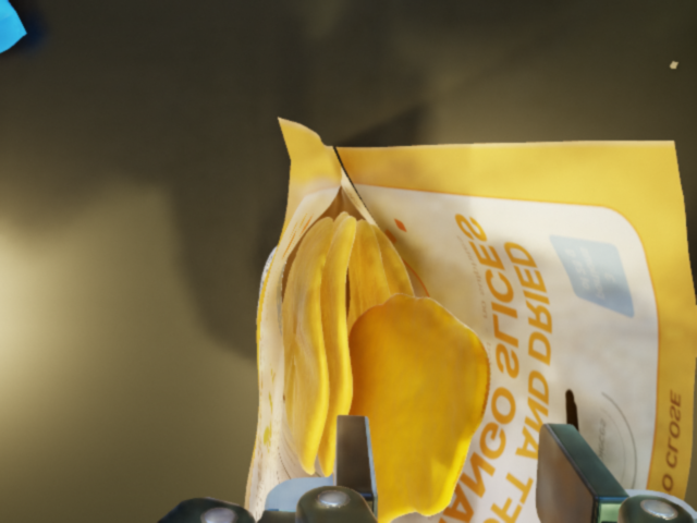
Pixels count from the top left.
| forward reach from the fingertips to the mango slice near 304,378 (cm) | 6.1 |
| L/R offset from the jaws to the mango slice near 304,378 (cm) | 3.6 to the left |
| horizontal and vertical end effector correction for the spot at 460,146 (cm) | 0.4 to the right; 6.8 up |
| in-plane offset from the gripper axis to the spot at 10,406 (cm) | 16.5 to the left; 4.4 down |
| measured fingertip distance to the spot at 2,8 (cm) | 23.2 |
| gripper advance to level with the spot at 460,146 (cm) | 2.4 |
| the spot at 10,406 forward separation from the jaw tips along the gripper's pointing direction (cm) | 14.3 |
